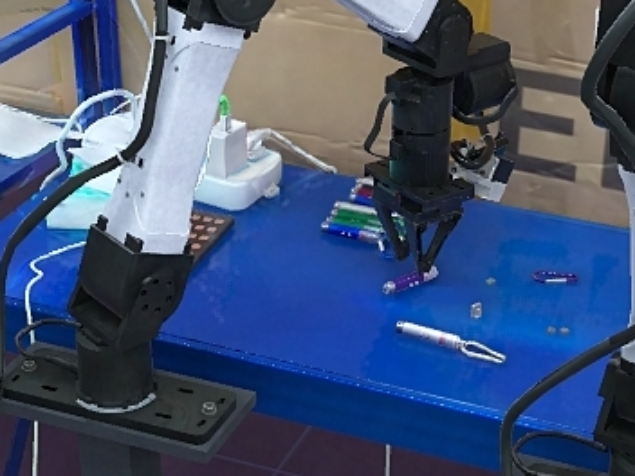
1. Find the distance between the white sheet at (13, 137) and the camera.
Somewhere near 1.72 m.
2. I want to know how far the white power strip at (239, 190) is from the camera.
Somewhere near 1.58 m.
3. what is distance of the point at (2, 246) to the camera
It's 1.52 m away.
4. Depth of the point at (156, 296) from the viewer?
Around 1.18 m.
5. Is the distance from the camera to the point at (49, 249) smaller than the distance from the camera to the point at (215, 384)?
no
